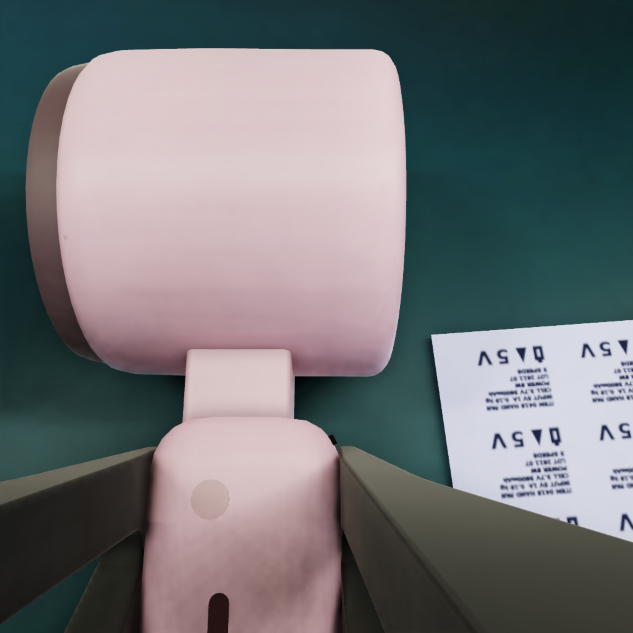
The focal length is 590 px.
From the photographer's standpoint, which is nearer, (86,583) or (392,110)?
(392,110)

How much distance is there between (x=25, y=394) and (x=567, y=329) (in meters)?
0.126

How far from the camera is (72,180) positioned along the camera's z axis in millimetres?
85

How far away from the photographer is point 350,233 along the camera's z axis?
0.280ft

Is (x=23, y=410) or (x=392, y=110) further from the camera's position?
(x=23, y=410)

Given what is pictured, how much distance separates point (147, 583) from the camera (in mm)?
79

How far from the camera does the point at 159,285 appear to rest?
8.8cm

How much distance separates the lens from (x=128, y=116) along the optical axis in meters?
0.086

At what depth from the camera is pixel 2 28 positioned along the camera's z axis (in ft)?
0.550

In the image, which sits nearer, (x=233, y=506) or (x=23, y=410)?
(x=233, y=506)

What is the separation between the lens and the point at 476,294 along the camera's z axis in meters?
0.143

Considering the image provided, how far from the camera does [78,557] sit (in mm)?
62

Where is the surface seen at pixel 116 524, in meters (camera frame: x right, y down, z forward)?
(-0.024, 0.025, 0.072)

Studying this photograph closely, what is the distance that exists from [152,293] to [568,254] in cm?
10.5

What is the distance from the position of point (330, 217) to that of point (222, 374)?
0.031m

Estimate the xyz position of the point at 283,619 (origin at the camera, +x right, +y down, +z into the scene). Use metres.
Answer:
(-0.004, 0.038, 0.075)

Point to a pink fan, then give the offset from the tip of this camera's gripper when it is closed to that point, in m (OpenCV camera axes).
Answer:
[264,174], offset (0.003, -0.048, -0.012)

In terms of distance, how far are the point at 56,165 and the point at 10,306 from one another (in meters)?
0.068
